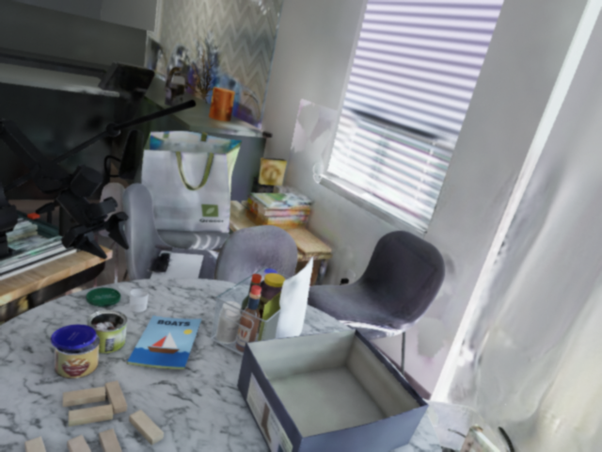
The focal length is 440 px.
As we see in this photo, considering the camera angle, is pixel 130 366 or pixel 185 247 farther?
pixel 185 247

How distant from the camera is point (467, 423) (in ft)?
6.38

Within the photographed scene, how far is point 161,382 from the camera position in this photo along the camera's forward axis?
0.97 meters

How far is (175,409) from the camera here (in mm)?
907

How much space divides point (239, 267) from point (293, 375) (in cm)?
74.9

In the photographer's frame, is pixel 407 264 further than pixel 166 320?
Yes

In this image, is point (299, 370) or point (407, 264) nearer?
point (299, 370)

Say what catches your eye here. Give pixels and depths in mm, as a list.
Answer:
- tote bag (192, 181): 2316 mm
- translucent white plastic scoop (135, 301): 1167 mm
- chair (385, 287): 2168 mm
- green can (102, 322): 1068 mm
- open box (357, 394): 1062 mm
- wooden block (150, 431): 825 mm

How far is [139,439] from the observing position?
82.3 centimetres

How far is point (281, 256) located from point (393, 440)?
3.517ft

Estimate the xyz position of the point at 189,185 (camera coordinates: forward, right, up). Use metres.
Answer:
(2.225, -0.561, 0.201)

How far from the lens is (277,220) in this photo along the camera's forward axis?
2768 millimetres

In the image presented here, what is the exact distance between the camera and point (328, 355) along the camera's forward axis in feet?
3.63

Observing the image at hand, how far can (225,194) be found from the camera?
7.944ft

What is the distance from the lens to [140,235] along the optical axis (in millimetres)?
2013

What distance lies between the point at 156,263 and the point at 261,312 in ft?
3.24

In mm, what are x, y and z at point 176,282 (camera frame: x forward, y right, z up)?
(1369, -386, -173)

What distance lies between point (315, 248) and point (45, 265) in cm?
156.8
